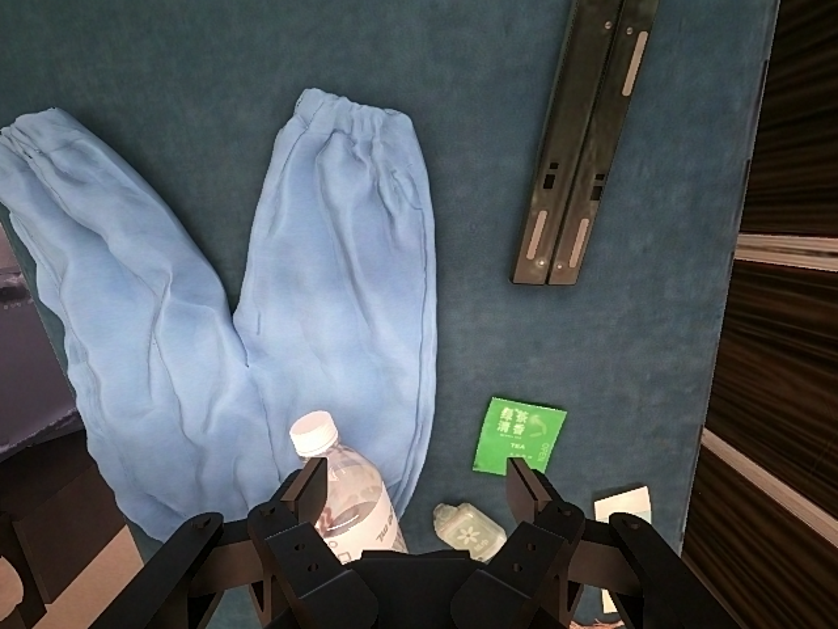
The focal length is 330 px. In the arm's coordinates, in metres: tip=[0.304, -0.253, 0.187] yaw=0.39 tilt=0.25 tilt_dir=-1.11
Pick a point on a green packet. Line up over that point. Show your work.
Green packet: at (529, 429)
Going straight down, the gripper lands at: (414, 341)
Error right in the image ≈ 0.127 m
Error up in the image ≈ -0.104 m
Image right, in the arm's axes = (cos(yaw), sin(yaw)) = (cos(0.39), sin(0.39)) = (0.925, 0.380)
Image up, in the arm's axes = (-sin(yaw), cos(yaw)) = (-0.380, 0.925)
Move = error right × image right + error up × image up = 0.127 × (0.925, 0.380) + (-0.104) × (-0.380, 0.925) = (0.157, -0.048) m
New position = tip + move = (0.304, -0.253) + (0.157, -0.048) = (0.461, -0.301) m
Distance to move = √(0.157² + (-0.048)²) = 0.164 m
Lined up before the move (within 0.02 m)? 0.164 ≥ 0.02, so no
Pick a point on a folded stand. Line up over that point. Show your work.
Folded stand: at (589, 39)
Going straight down, the gripper lands at: (414, 341)
Error right in the image ≈ 0.139 m
Error up in the image ≈ 0.256 m
Image right, in the arm's axes = (cos(yaw), sin(yaw)) = (cos(0.39), sin(0.39)) = (0.925, 0.380)
Image up, in the arm's axes = (-sin(yaw), cos(yaw)) = (-0.380, 0.925)
Move = error right × image right + error up × image up = 0.139 × (0.925, 0.380) + 0.256 × (-0.380, 0.925) = (0.031, 0.290) m
New position = tip + move = (0.304, -0.253) + (0.031, 0.290) = (0.335, 0.037) m
Distance to move = √(0.031² + 0.290²) = 0.292 m
Lined up before the move (within 0.02 m)? 0.292 ≥ 0.02, so no
